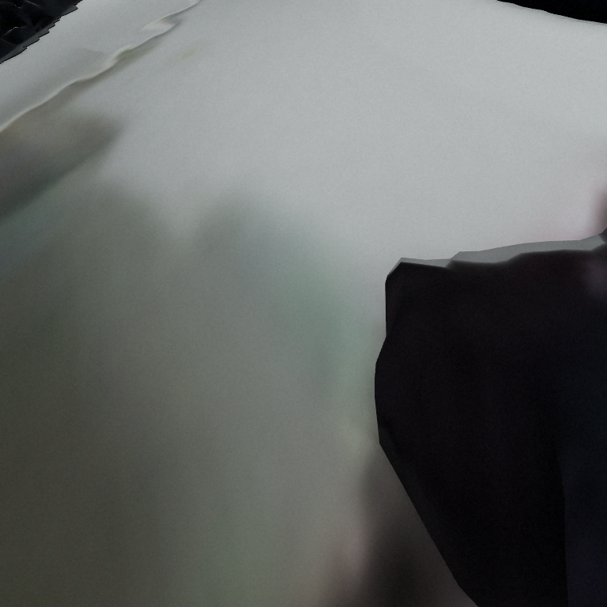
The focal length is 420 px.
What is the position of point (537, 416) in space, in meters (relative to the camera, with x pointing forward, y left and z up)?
(0.105, -0.059, -0.029)

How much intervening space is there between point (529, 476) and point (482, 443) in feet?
0.040

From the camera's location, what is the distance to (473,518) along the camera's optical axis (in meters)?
0.101

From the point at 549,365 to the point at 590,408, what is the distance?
1.4cm

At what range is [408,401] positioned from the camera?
11.5cm

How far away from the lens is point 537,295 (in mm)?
125

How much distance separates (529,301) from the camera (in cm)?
12.5

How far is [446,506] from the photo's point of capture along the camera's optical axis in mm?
104

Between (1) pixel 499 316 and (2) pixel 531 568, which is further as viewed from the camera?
(1) pixel 499 316

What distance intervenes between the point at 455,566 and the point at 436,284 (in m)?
0.079

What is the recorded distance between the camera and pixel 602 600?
7.7cm

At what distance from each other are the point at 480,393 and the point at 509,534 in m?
0.033

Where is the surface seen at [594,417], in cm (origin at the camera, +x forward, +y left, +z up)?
(9.8, -6.9, -2.7)

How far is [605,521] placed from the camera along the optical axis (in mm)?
84

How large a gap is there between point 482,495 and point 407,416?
0.025m

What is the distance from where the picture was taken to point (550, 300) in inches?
4.85

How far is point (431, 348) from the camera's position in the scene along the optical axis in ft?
0.396

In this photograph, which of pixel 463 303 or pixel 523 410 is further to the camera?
pixel 463 303

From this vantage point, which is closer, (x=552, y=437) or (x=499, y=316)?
(x=552, y=437)

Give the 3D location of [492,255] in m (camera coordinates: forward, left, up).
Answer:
(0.141, -0.064, 0.016)

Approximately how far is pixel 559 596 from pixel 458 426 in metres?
0.040
